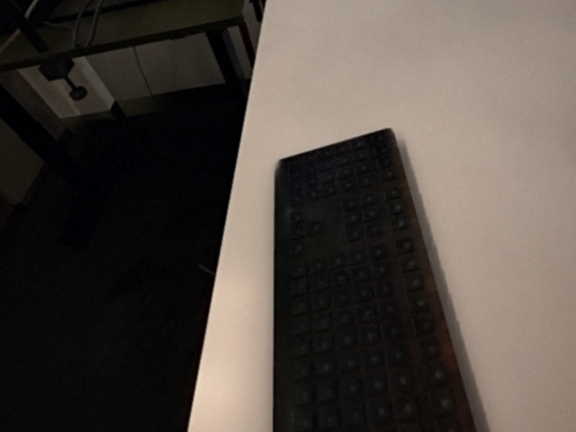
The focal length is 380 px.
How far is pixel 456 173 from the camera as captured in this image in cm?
42.5

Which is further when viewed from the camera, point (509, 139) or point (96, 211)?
point (96, 211)

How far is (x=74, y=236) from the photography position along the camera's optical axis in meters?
1.603

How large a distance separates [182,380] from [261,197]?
98.0 centimetres

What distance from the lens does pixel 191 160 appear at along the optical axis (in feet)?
6.069

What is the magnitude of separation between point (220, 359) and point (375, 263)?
0.171 meters

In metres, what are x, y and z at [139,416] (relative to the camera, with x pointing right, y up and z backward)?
(-0.458, -0.619, -1.188)

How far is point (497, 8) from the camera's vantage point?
0.591m

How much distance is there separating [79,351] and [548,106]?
1.526 m

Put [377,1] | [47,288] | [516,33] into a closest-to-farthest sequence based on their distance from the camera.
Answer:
[516,33], [377,1], [47,288]

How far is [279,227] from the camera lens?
1.383ft

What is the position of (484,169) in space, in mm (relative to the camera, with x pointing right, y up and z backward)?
(217, 52, -420)

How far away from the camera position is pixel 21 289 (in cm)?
160.8

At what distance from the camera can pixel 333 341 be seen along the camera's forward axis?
33.0 cm

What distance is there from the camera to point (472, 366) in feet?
1.016

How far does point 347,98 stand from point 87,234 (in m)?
1.541

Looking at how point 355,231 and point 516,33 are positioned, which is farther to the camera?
point 516,33

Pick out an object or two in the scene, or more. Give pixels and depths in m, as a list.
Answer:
- black keyboard (342, 341): 0.324 m
